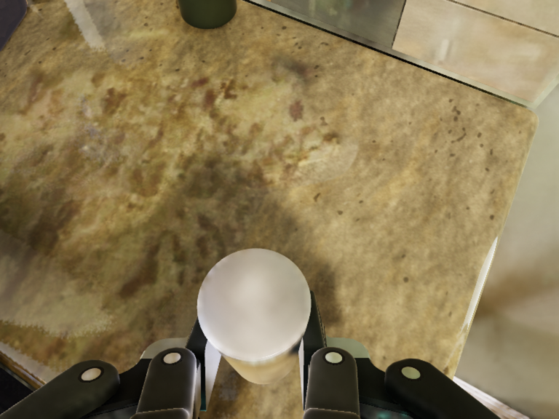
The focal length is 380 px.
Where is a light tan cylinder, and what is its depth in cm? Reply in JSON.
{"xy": [249, 330], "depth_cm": 10.1}
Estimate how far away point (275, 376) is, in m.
0.144
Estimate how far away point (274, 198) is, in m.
0.232
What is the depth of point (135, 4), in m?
0.309
